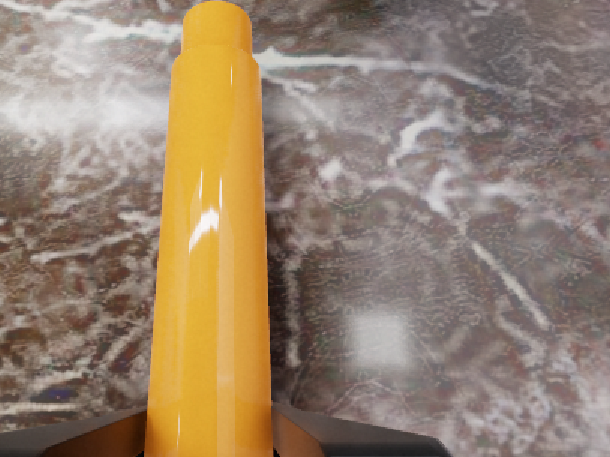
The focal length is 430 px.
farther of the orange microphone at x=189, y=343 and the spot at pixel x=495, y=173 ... The spot at pixel x=495, y=173.
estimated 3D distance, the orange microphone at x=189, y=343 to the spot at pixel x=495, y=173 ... 5.4 inches.
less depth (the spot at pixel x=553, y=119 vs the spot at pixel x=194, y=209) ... The spot at pixel x=194, y=209.
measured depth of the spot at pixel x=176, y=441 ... 4.0 inches.
